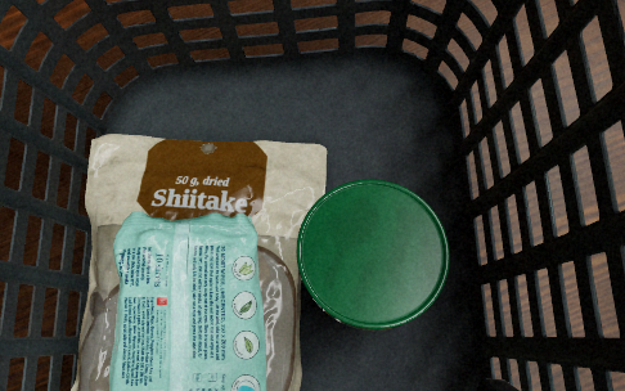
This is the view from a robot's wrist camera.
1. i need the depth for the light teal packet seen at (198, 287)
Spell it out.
Twenty-nine centimetres.
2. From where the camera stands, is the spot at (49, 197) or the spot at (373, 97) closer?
The spot at (49, 197).
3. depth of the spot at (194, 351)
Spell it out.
Twenty-nine centimetres.
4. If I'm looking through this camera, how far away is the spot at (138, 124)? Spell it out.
Thirty-seven centimetres.
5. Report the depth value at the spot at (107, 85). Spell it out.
Thirty-four centimetres.
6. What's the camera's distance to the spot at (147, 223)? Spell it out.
Twenty-nine centimetres.
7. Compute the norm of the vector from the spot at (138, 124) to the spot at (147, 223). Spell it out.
Eleven centimetres.
